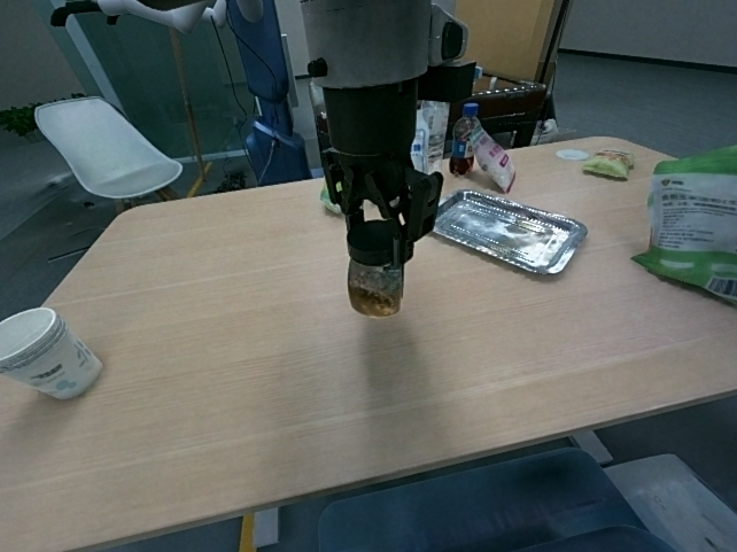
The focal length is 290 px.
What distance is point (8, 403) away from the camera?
336mm

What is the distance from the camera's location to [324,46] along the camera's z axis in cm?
18.2

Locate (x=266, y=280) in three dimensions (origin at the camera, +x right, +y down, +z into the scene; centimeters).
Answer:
(-17.9, 0.8, 48.6)

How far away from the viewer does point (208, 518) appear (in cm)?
25.9

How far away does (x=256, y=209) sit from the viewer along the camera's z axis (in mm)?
668

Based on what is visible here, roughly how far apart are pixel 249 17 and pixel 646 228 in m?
1.556

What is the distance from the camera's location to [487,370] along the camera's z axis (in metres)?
0.358

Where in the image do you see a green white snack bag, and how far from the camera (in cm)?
(710, 219), 40.4 cm

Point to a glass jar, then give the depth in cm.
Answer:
[387,281], 31.4 cm

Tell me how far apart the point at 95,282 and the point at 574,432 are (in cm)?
75.2

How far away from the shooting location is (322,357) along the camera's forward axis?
375mm

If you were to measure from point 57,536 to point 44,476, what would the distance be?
0.069 m

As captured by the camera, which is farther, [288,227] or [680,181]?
[288,227]

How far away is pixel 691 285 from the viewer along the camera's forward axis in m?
0.449

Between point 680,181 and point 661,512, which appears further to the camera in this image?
point 661,512

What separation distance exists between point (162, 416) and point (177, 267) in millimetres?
291

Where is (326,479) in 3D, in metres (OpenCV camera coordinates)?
(-0.043, 0.195, 0.279)

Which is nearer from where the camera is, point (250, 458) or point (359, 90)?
point (359, 90)

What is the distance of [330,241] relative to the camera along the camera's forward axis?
1.843 ft

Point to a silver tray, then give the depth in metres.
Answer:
[488,219], 0.592 metres

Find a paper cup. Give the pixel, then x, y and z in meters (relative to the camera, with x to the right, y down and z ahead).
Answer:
(78, 365), at (-0.355, 0.109, 0.330)
